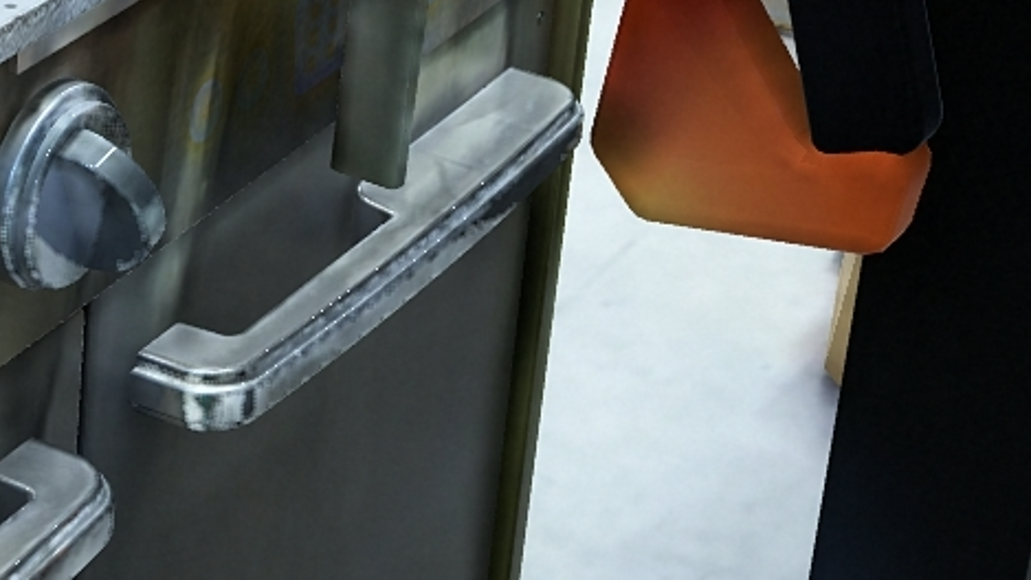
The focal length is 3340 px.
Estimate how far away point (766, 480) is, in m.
1.743
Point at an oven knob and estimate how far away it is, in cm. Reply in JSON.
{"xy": [91, 176], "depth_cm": 82.5}
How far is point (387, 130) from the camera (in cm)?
75.5
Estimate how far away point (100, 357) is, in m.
0.909
